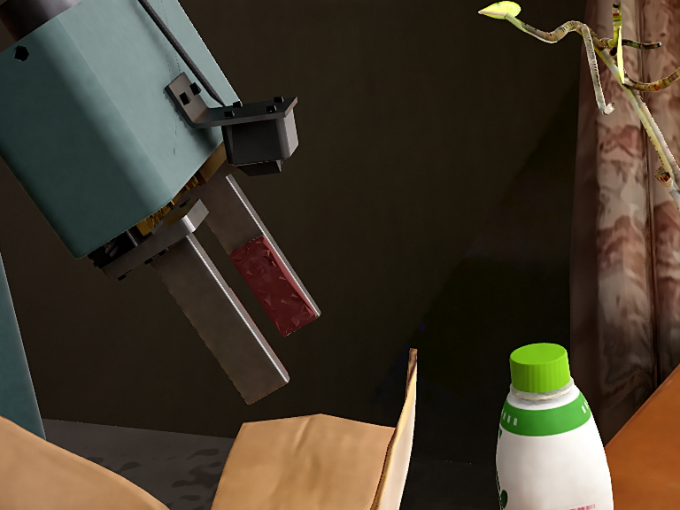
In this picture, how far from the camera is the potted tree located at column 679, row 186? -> approx. 0.737 metres
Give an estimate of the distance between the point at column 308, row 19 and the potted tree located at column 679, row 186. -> approx. 1.617 metres
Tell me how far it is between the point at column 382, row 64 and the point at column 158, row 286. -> approx. 0.493 metres
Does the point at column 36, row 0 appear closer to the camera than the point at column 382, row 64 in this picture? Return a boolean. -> true
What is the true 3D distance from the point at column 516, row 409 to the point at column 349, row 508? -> approx. 0.195 metres
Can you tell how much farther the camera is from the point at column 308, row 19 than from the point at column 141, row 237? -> approx. 1.643 metres
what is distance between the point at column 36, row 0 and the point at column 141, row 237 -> approx. 0.097 metres
